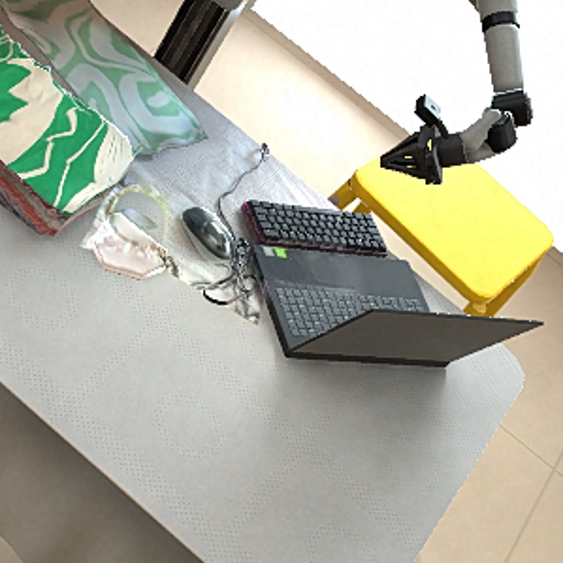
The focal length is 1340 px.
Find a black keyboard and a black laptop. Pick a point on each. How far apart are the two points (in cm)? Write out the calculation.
Black keyboard: at (311, 232), depth ≈ 254.1 cm
Black laptop: at (322, 311), depth ≈ 243.6 cm
Gap across the image ≈ 15.0 cm
Depth gap = 254.1 - 243.6 = 10.5 cm
Distance = sqrt(gap across the image^2 + depth gap^2) = sqrt(15.0^2 + 10.5^2) = 18.3 cm
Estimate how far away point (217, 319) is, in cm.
234.5
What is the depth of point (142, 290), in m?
2.314
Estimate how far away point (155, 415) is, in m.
2.151
